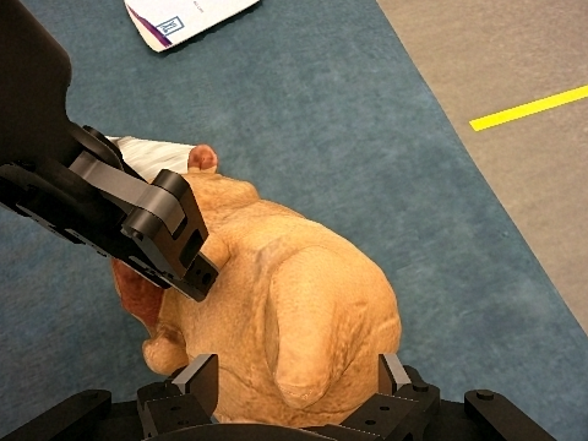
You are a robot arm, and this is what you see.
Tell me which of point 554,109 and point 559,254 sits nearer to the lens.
point 559,254

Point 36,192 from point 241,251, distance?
roughly 11.8 cm

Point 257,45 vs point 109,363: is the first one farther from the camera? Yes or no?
yes

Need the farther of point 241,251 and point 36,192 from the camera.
point 241,251

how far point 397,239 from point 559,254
roughly 101.2 cm

